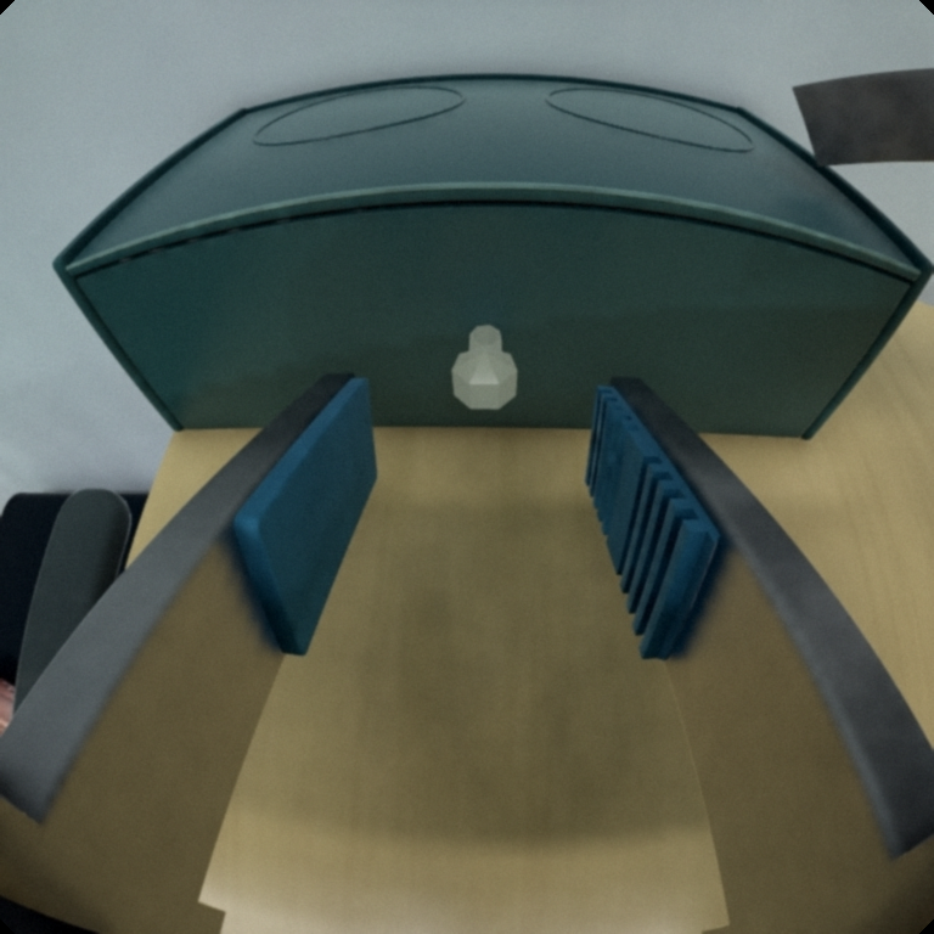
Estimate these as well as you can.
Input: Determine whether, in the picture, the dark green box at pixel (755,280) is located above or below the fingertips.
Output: The dark green box at pixel (755,280) appears above the fingertips in the picture.
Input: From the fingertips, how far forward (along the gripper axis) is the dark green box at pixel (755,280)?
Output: Approx. 19 mm.
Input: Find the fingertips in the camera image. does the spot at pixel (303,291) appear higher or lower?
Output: The spot at pixel (303,291) is higher in the camera image.
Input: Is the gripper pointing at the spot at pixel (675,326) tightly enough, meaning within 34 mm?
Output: No.
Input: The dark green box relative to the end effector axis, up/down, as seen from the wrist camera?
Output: That's 33 mm up, gripper frame.
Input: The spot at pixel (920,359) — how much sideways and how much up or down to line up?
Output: 260 mm right and 13 mm up should do it.
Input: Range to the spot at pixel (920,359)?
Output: That's 161 mm.
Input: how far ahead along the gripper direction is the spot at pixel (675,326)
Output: Close to 28 mm.
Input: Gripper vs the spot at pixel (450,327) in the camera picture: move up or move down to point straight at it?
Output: Shift up.
